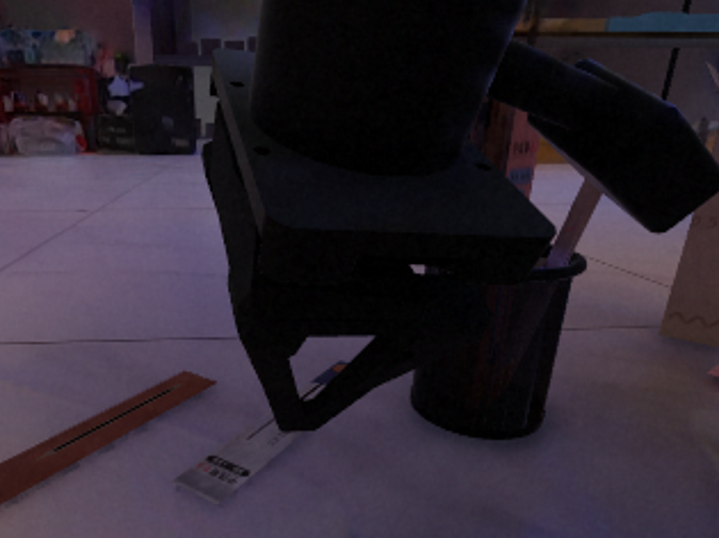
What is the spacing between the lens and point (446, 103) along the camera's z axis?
4.74 inches

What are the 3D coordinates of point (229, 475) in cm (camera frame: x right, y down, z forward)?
(-6.8, 10.8, 25.7)

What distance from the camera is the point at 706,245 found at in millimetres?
488

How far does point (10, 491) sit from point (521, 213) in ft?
0.850

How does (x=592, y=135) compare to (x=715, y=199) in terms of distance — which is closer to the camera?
(x=592, y=135)

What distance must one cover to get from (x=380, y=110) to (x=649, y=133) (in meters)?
0.078

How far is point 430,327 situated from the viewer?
13.5 cm

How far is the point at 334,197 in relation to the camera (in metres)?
0.112

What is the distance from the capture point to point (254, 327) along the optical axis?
0.117 metres

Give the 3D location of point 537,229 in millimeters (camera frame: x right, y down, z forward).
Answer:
(36, -8, 123)

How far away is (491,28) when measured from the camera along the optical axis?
11.6 centimetres

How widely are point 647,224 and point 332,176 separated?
108 mm

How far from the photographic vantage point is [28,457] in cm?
25.1

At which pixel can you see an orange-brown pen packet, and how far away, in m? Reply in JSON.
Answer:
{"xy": [74, 447], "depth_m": 0.263}

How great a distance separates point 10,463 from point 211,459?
4.27 inches

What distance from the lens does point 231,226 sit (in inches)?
5.29

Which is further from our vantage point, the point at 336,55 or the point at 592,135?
the point at 592,135

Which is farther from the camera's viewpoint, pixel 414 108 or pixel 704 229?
pixel 704 229
